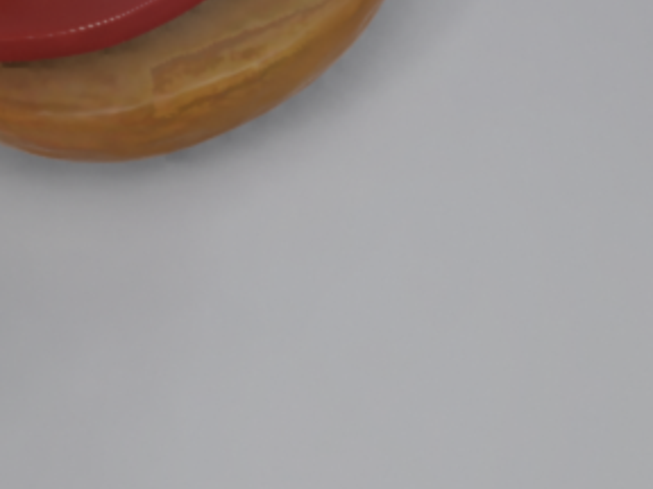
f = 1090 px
i need the depth for the surface at x=39, y=202
Round it. roughly 16 cm
i need the depth for the surface at x=520, y=225
Round it. roughly 16 cm
i need the depth for the surface at x=309, y=284
Round it. roughly 16 cm
i need the depth for the surface at x=452, y=252
Round it. roughly 16 cm
i need the depth for the surface at x=468, y=342
Round it. roughly 16 cm
i need the depth for the surface at x=332, y=207
Round it. roughly 16 cm
